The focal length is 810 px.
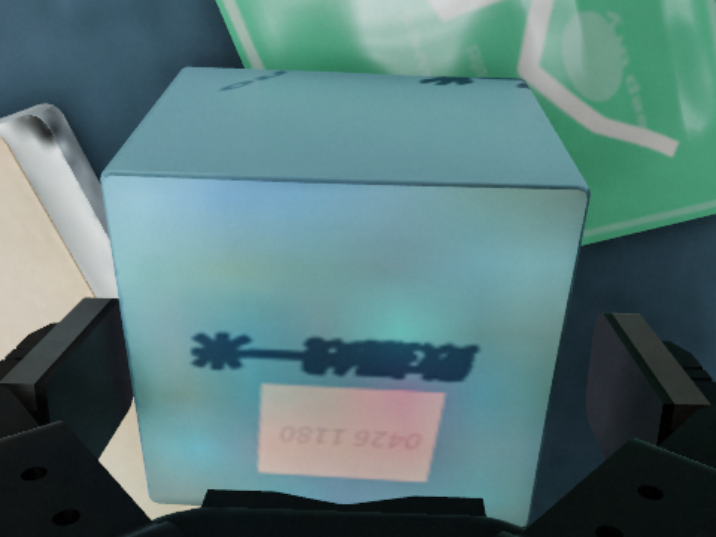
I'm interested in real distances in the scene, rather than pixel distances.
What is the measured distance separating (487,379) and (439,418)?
1.2 cm

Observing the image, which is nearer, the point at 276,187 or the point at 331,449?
the point at 276,187

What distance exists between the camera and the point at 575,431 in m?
0.226

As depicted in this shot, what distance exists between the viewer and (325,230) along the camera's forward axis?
125 millimetres

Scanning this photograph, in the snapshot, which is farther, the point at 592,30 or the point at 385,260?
the point at 592,30

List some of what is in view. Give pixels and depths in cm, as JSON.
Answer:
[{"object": "light blue box", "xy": [255, 276], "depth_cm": 13.1}]

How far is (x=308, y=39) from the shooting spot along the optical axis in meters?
0.173

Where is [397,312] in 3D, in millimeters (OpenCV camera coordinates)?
(6, 7, 132)

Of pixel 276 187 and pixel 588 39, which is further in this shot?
pixel 588 39

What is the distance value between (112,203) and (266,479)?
0.062 m

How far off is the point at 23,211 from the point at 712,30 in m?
0.157

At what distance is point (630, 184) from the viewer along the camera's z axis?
186mm

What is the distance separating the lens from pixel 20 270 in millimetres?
196

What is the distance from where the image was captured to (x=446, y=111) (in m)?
0.151

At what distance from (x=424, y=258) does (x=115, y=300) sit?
0.056 metres

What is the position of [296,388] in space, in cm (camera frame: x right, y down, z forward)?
(-1.1, 2.1, 14.2)

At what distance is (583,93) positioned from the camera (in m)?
0.173

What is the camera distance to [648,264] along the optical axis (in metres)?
0.202
